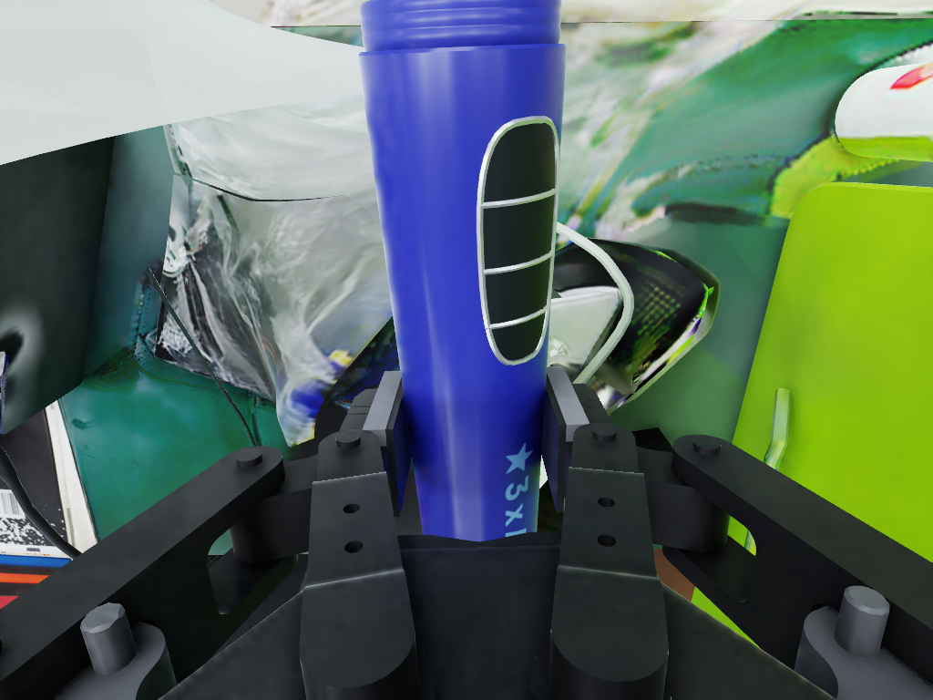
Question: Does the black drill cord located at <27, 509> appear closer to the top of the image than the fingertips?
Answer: No.

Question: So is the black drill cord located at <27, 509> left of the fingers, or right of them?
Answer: Left.

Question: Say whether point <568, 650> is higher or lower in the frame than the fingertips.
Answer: Lower.

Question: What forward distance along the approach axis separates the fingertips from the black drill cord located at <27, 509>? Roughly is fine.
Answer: 0.19 metres.

